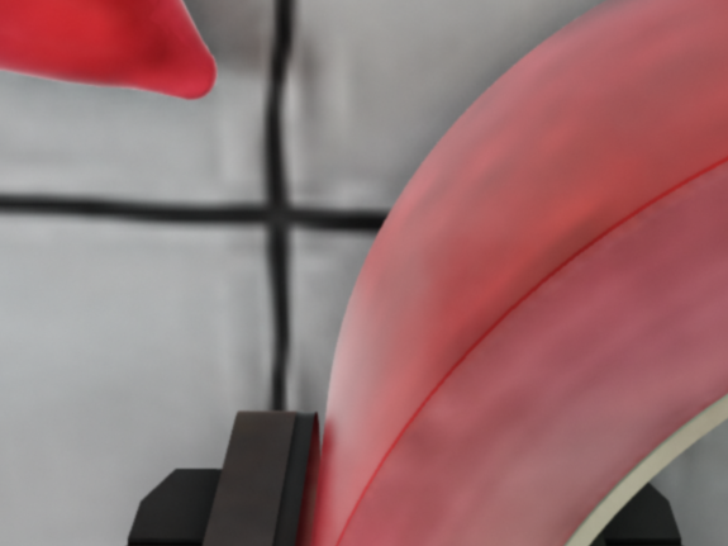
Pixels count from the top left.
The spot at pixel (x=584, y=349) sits 0.078 m from the camera.
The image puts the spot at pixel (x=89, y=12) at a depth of 0.110 m.
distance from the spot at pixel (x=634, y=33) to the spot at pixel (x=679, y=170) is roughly 0.029 m
